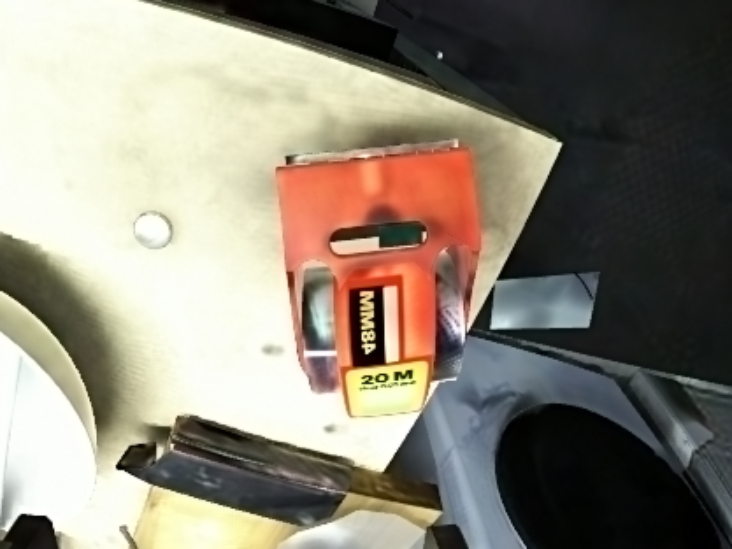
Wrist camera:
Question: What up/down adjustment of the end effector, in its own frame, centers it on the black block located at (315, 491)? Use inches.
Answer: down by 2.8

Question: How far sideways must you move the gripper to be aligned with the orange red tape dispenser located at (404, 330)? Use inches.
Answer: right by 1.8

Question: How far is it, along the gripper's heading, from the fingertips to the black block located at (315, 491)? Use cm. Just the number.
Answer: 13.0

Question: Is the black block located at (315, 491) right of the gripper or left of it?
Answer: right

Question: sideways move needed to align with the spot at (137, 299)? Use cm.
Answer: left by 5.0

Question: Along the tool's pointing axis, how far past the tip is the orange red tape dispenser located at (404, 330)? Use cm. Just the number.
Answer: 5.6

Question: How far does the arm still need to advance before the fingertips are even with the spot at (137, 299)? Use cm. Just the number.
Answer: 12.5

